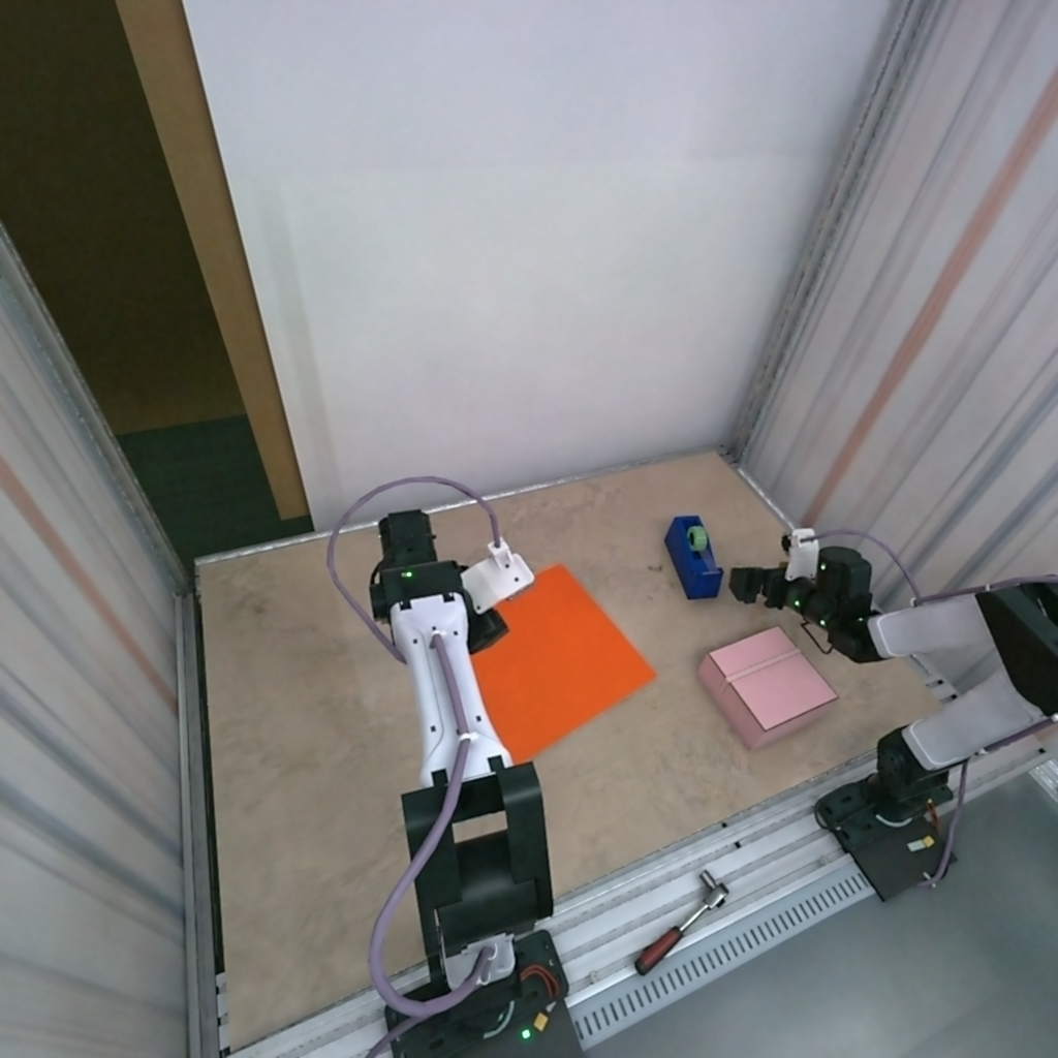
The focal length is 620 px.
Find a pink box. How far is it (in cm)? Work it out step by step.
Pixel: (776, 698)
Endpoints: (723, 713), (804, 657)
Size in pixels = sqrt((804 - 723)^2 + (713 - 657)^2) = 98 px
Physical size ≈ 15.7 cm
Distance = focal length * physical size / size in pixels = 620 * 15.7 / 98 = 99.3 cm
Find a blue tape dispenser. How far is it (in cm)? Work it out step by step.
Pixel: (685, 548)
Endpoints: (678, 516), (710, 598)
Size in pixels = sqrt((710 - 678)^2 + (598 - 516)^2) = 88 px
Physical size ≈ 16.3 cm
Distance = focal length * physical size / size in pixels = 620 * 16.3 / 88 = 114.8 cm
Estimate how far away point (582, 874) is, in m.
0.80
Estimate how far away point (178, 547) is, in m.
2.13
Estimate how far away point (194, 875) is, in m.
0.81
